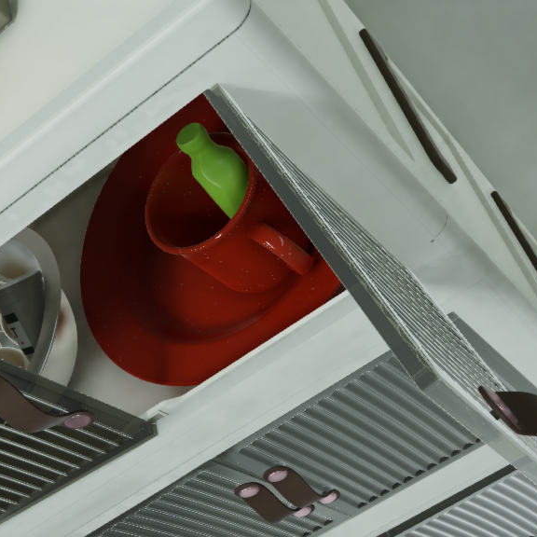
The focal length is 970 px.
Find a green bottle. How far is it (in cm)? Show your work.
Pixel: (226, 178)
Endpoints: (197, 181), (233, 150)
Apparent size = √((233 - 197)² + (181 - 150)²) = 48 px
Actual size ≈ 3.0 cm
Distance from the camera = focal length × actual size / apparent size = 970 × 3.0 / 48 = 60.6 cm
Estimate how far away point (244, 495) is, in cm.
71.9
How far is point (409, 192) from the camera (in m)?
0.513
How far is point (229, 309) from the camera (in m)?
0.682
